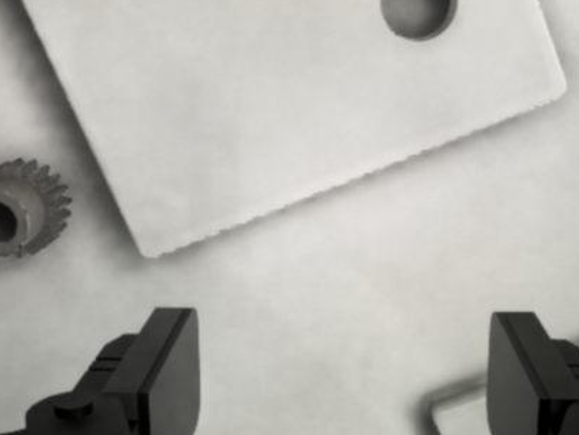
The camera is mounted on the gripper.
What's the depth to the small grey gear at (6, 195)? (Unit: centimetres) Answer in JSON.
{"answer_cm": 19.9}
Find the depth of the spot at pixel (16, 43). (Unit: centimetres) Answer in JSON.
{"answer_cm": 21.1}
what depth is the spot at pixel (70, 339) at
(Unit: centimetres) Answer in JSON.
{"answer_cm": 22.9}
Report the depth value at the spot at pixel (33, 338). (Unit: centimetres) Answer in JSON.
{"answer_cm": 23.0}
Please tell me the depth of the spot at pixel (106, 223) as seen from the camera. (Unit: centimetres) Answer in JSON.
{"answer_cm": 22.1}
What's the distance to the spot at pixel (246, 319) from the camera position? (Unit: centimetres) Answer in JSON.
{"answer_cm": 22.5}
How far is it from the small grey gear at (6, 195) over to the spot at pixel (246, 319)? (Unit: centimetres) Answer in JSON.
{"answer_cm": 6.6}
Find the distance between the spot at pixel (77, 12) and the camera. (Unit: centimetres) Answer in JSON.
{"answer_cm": 19.5}
